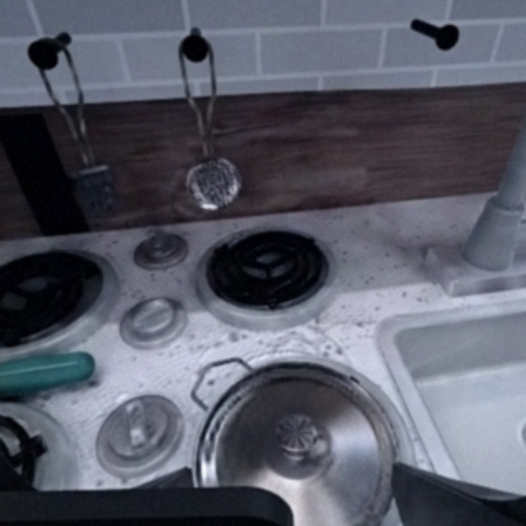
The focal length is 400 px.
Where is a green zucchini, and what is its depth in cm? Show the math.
Location: (21, 383)
Opposite edges: (35, 356), (41, 390)
Size in the image = √((41 − 35)² + (390 − 356)²) = 35 px
True size ≈ 2.3 cm
Depth = focal length × true size ÷ size in the image = 400 × 2.3 ÷ 35 = 26.3 cm
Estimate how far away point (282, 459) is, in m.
0.192
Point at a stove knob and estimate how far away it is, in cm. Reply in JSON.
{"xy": [143, 426], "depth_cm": 24.1}
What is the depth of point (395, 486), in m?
0.144
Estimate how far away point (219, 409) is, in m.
0.217
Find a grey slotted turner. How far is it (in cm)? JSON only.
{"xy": [94, 171], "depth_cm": 34.7}
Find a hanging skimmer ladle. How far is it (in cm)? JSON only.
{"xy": [232, 172], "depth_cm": 35.7}
